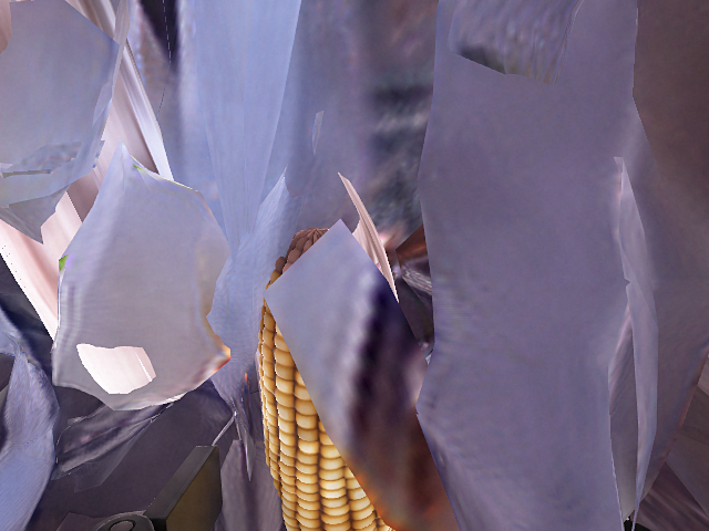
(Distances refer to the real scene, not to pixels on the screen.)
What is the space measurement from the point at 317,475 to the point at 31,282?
105mm

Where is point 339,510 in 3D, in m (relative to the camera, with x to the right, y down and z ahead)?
(-0.005, 0.082, 0.156)

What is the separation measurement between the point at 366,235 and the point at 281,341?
0.044 meters

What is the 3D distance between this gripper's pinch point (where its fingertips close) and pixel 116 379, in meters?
0.079

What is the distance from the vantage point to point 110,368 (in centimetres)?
15.4

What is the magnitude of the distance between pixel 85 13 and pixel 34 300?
85 mm

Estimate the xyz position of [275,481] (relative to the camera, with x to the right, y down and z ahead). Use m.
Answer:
(-0.028, 0.077, 0.164)

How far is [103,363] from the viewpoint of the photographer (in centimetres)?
15.2

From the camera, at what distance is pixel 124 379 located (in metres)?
0.158

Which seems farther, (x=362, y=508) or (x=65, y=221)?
(x=362, y=508)

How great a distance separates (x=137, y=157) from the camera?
0.130 metres

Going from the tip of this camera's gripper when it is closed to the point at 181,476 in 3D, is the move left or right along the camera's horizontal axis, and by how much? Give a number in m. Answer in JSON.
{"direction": "left", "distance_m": 0.041}

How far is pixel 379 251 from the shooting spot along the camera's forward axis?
0.449 feet

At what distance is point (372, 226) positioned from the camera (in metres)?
0.136

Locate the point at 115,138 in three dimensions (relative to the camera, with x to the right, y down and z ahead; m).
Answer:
(-0.063, -0.033, 0.123)

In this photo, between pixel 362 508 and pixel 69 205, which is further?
pixel 362 508

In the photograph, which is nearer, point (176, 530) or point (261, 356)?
point (176, 530)

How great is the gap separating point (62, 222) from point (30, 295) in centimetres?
3.5

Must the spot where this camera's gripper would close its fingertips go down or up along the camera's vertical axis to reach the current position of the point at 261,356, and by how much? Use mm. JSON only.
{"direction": "up", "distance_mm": 35}

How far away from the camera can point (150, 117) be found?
13.5 centimetres

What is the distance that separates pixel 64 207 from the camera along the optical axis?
0.398 feet

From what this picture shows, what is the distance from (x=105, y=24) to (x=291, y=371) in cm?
10.3

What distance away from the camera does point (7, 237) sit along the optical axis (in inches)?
4.98

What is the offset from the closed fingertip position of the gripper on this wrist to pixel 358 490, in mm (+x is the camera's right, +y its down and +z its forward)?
(7, 11, 1)
